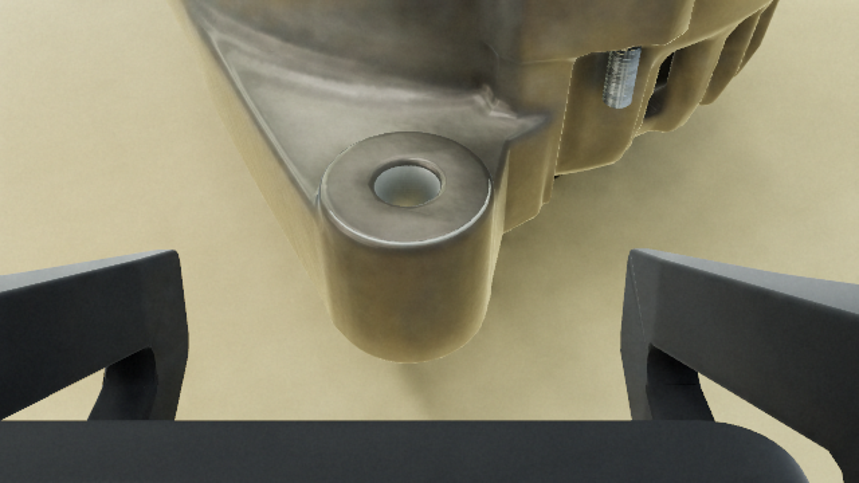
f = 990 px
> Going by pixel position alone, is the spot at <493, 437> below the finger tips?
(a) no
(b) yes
b
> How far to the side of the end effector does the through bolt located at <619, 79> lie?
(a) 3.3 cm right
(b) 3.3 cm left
a
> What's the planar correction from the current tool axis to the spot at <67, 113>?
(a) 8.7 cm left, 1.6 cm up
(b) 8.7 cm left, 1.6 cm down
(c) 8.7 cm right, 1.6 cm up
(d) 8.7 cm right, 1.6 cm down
b
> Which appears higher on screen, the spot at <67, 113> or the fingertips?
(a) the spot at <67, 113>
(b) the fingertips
a
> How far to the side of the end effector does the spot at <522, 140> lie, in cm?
1.8 cm right
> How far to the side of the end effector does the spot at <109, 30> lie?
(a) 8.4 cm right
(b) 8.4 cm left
b
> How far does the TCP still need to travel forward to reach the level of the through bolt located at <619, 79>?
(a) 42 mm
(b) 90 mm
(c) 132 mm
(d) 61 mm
a
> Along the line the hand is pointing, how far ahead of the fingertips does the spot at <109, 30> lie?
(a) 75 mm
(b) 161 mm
b
